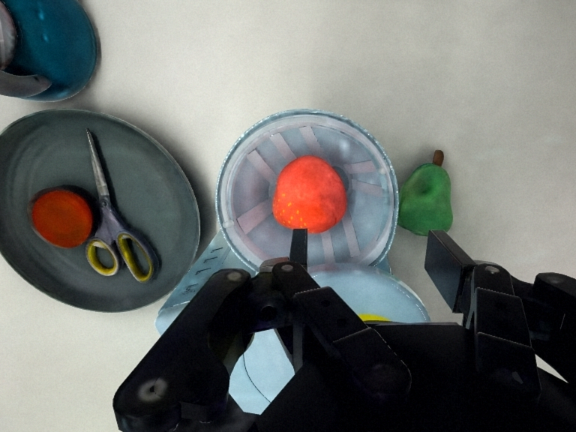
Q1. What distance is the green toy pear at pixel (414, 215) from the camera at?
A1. Around 34.3 cm.

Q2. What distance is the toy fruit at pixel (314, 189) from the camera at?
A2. Around 20.6 cm.

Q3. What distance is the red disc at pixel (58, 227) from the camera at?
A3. Around 41.2 cm.

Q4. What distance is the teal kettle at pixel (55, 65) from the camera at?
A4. Around 34.0 cm.

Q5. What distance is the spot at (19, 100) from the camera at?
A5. Around 39.7 cm.

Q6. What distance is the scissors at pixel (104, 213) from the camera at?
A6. Around 41.7 cm.

